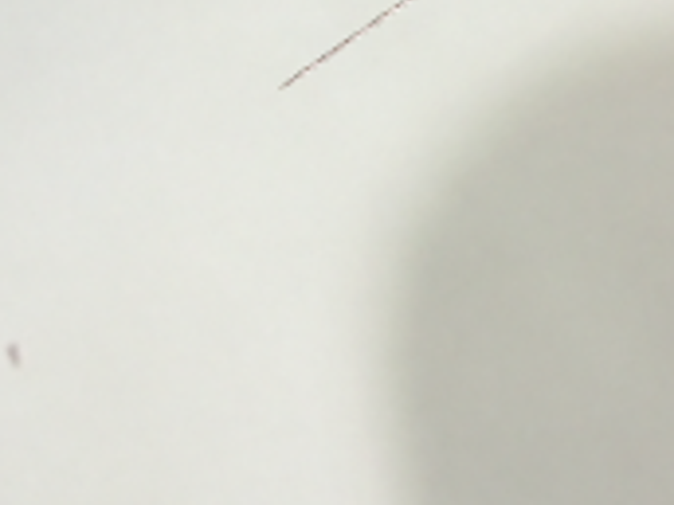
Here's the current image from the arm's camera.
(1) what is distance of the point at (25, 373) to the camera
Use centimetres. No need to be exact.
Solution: 19 centimetres
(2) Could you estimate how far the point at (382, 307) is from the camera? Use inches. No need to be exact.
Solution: 8 inches
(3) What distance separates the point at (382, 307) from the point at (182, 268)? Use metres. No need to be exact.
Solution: 0.03 metres
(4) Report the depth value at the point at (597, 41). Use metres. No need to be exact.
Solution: 0.20 metres
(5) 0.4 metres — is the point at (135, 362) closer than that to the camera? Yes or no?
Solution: Yes
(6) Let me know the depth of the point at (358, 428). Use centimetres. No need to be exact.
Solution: 20 centimetres
